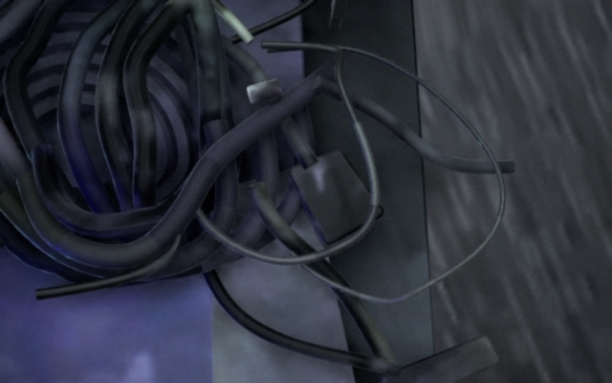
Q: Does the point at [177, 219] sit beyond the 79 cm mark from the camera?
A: No
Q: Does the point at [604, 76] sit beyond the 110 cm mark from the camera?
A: Yes
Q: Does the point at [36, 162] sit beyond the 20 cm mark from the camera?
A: Yes
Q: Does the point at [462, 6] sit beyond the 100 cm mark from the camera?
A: Yes
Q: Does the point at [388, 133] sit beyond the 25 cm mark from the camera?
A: Yes
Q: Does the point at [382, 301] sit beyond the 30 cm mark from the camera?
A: Yes
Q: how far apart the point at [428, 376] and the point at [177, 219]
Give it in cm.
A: About 14.5 cm
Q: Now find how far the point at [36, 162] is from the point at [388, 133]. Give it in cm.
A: About 17.6 cm
